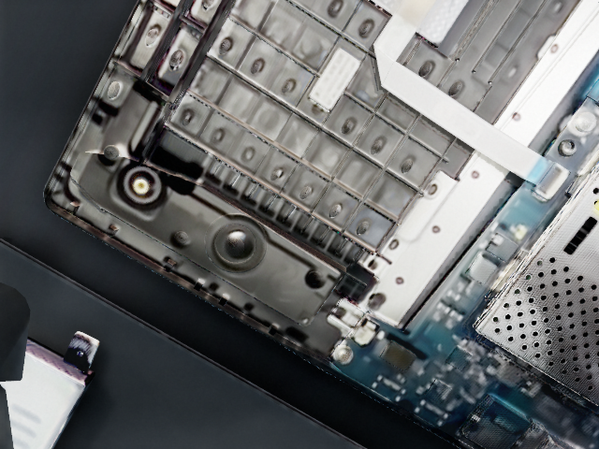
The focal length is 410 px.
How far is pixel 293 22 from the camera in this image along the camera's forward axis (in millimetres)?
114

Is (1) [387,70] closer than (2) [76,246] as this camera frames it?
Yes

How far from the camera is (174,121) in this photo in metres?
0.120

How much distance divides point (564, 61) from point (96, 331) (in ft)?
0.555

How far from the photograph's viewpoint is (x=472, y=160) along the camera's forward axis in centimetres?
12.1

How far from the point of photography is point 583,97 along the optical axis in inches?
4.64

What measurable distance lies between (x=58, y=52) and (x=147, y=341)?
9.7 centimetres

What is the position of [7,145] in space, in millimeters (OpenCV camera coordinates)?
(-94, -25, 130)

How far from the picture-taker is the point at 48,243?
0.448 feet

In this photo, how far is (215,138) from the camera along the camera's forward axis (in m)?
0.121

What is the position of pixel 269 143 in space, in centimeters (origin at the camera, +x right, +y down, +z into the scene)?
(-0.9, -2.4, 12.1)

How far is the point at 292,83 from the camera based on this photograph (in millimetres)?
117

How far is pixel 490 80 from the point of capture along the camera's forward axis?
0.381 feet

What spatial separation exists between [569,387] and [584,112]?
0.273 feet

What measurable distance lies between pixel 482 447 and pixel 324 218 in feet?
0.313

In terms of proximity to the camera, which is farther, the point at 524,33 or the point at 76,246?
the point at 76,246
